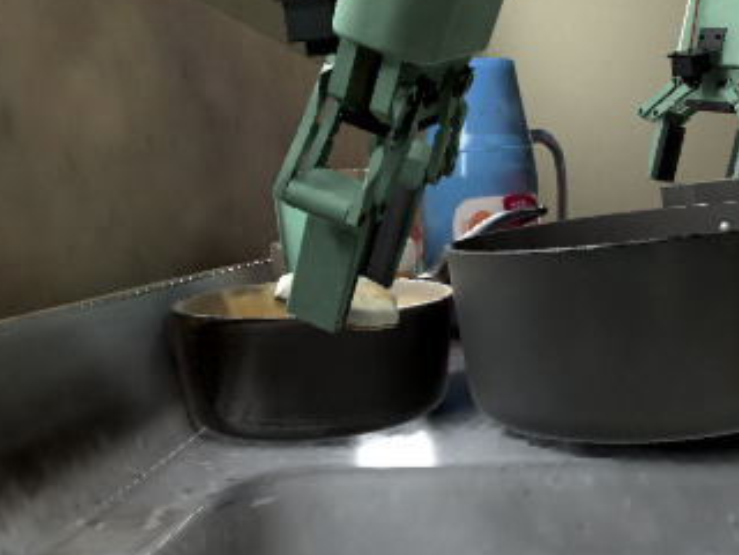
Range to the air fryer pan at (661, 313)? In millimetres, please. Number only. 438
What is the true 3D distance from the air fryer pan at (661, 313) to the spot at pixel (439, 542)? In millimetres, please. Number only. 152
camera to the spot at pixel (439, 542) distance pls
In millimetres, please. Number only. 460
Of the spot at pixel (643, 530) and the spot at pixel (617, 218), which lies nearer to the camera? spot at pixel (643, 530)
What distance is there between the spot at pixel (617, 218) and the spot at pixel (721, 528)? In millimetres, please. Number only. 271
Tell me the distance between the camera and the spot at pixel (486, 549). In millimetres, please. Number only. 454
